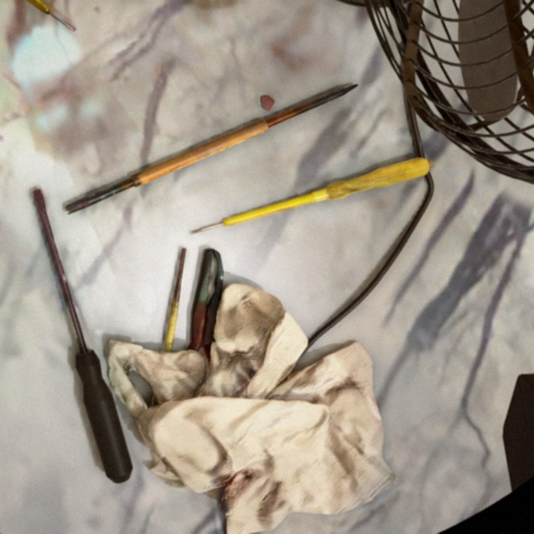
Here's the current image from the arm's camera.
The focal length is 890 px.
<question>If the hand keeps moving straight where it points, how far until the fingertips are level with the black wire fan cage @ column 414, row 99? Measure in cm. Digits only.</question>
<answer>39.2</answer>
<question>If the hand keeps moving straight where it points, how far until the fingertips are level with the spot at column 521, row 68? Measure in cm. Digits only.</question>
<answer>27.4</answer>
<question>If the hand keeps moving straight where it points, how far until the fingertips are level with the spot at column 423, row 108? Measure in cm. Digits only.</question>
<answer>37.6</answer>
